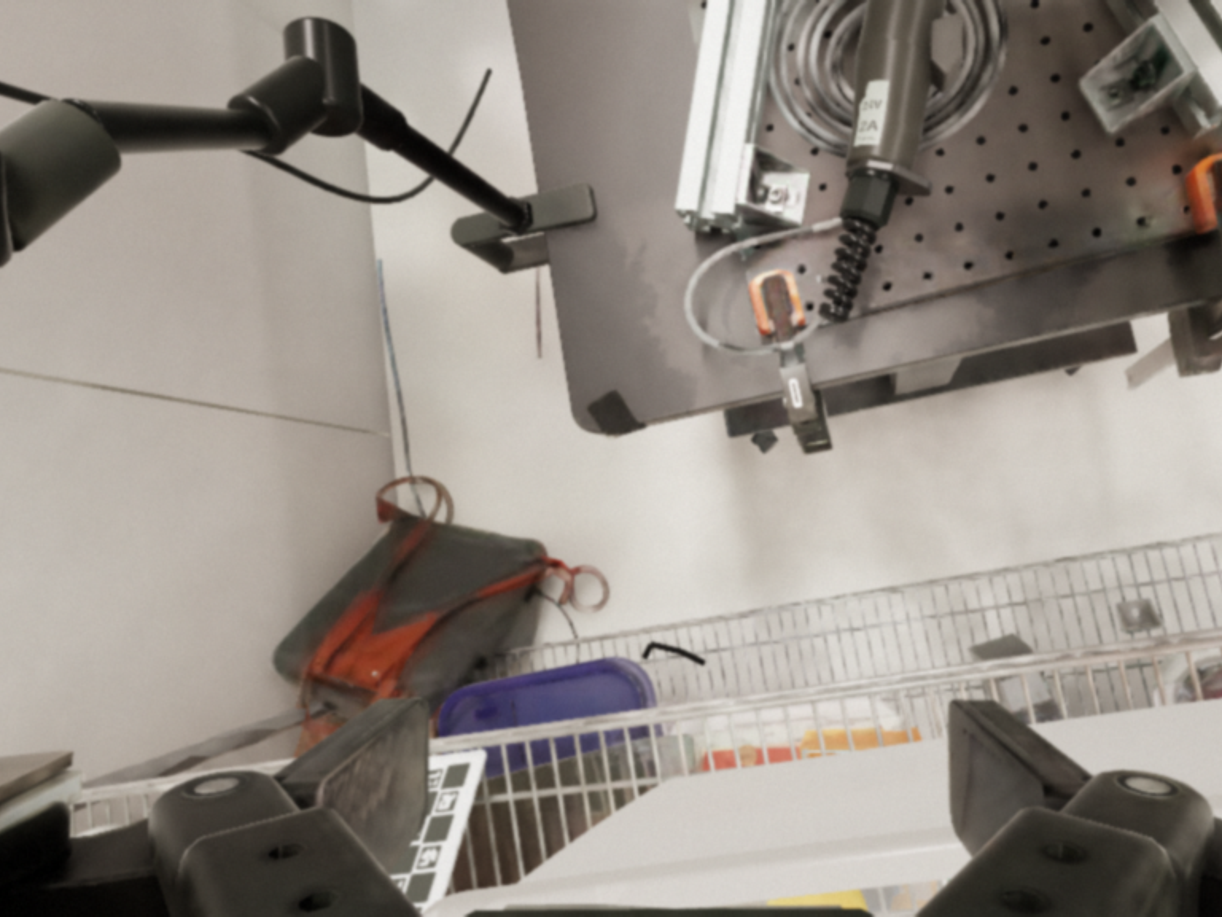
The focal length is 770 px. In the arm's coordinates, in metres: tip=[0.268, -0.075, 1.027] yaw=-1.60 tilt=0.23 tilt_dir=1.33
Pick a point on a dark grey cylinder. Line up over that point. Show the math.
Dark grey cylinder: pixel (899, 40)
Going straight down, the gripper lands at: (860, 534)
Error right in the image: about 0.048 m
Error up in the image: about 0.314 m
Image right, in the arm's axes = (cos(yaw), sin(yaw)) = (cos(-1.60), sin(-1.60)) = (-0.029, -1.000)
Image up, in the arm's axes = (-sin(yaw), cos(yaw)) = (1.000, -0.029)
Move = error right * image right + error up * image up = 0.048 * (-0.029, -1.000) + 0.314 * (1.000, -0.029) = (0.313, -0.057) m
Target = tip + move = (0.268, -0.075) + (0.313, -0.057) = (0.581, -0.132) m
Length of the move = sqrt(0.313^2 + (-0.057)^2) = 0.318 m
Already lined up (within 0.02 m)? 0.318 >= 0.02, so no
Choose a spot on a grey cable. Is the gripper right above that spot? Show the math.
Grey cable: pixel (777, 347)
Going straight down, the gripper lands at: (860, 534)
Error right in the image: about -0.027 m
Error up in the image: about 0.139 m
Image right, in the arm's axes = (cos(yaw), sin(yaw)) = (cos(-1.60), sin(-1.60)) = (-0.029, -1.000)
Image up, in the arm's axes = (-sin(yaw), cos(yaw)) = (1.000, -0.029)
Move = error right * image right + error up * image up = -0.027 * (-0.029, -1.000) + 0.139 * (1.000, -0.029) = (0.140, 0.023) m
Target = tip + move = (0.268, -0.075) + (0.140, 0.023) = (0.408, -0.052) m
Length of the move = sqrt(0.140^2 + 0.023^2) = 0.142 m
Lined up (within 0.02 m)? 0.142 >= 0.02, so no
